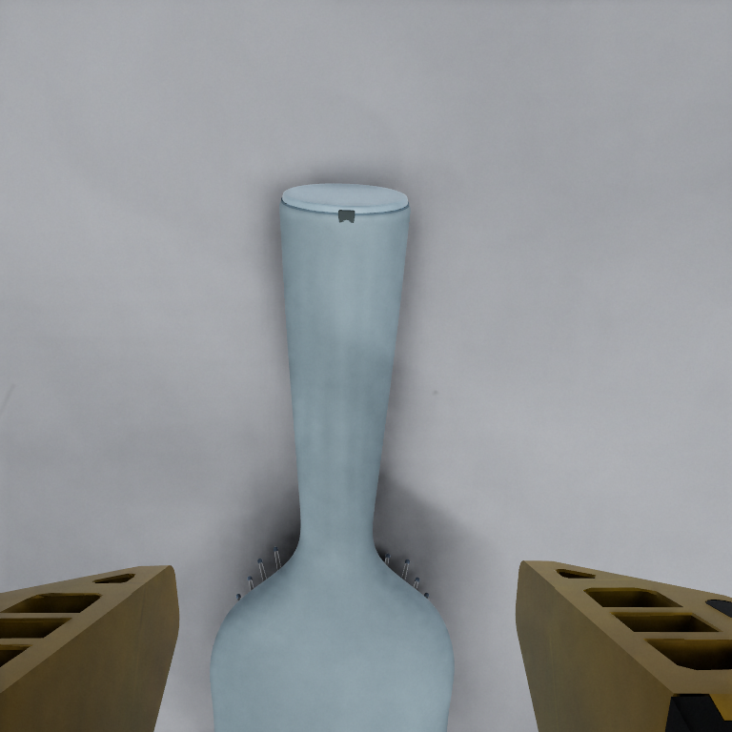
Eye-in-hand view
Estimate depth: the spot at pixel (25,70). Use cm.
Approximately 17.5 cm.
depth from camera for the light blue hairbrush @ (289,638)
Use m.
Approximately 0.205 m.
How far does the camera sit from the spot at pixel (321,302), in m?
Approximately 0.169 m.
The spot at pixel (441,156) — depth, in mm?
Approximately 183 mm.
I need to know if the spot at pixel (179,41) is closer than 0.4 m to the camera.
Yes.
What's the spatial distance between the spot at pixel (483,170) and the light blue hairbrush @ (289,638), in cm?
Approximately 13.4 cm.
